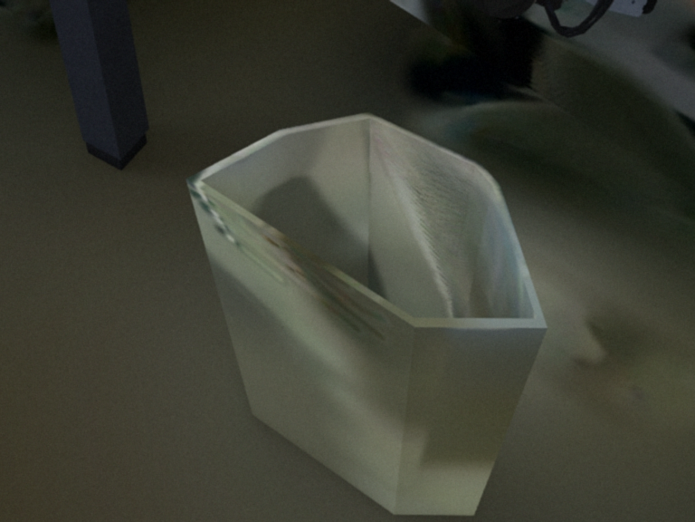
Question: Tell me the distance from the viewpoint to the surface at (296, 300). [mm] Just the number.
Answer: 891

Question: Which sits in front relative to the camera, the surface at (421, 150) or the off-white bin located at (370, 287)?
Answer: surface at (421, 150)

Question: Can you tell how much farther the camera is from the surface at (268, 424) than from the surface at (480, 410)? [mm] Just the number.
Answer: 202

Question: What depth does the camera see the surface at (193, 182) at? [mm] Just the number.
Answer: 863

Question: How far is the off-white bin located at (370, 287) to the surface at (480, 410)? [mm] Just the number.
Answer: 169

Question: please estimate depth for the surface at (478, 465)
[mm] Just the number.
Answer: 984

